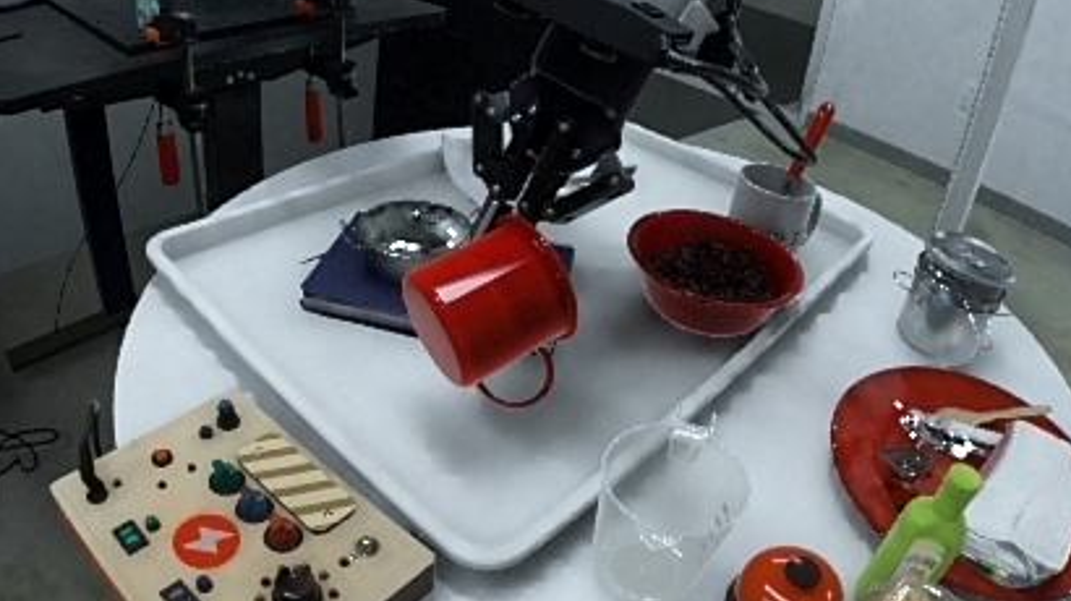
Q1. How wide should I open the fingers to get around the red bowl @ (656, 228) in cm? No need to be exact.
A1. 14 cm

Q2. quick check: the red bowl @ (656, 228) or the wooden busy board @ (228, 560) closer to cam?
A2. the wooden busy board

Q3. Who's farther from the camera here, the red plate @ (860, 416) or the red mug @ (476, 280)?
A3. the red plate

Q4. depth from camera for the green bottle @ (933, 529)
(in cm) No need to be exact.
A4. 36 cm

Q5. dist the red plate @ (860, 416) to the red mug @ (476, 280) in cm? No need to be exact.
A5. 33 cm

